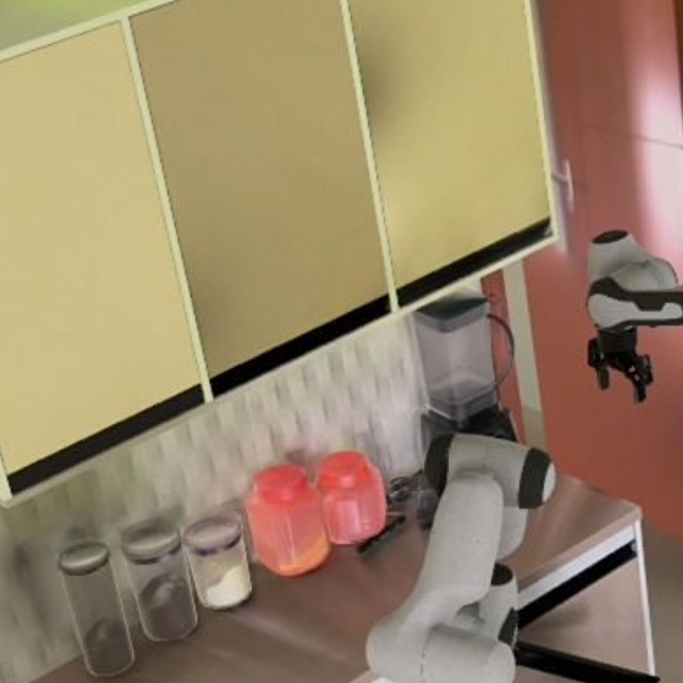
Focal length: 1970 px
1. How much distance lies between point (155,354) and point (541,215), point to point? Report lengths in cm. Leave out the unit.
88
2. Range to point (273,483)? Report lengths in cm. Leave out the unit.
390
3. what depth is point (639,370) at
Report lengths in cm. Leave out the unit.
364
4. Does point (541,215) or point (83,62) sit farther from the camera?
point (541,215)
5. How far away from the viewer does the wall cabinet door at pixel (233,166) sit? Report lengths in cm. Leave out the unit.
333
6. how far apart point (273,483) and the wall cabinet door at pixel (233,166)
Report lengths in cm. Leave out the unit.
81
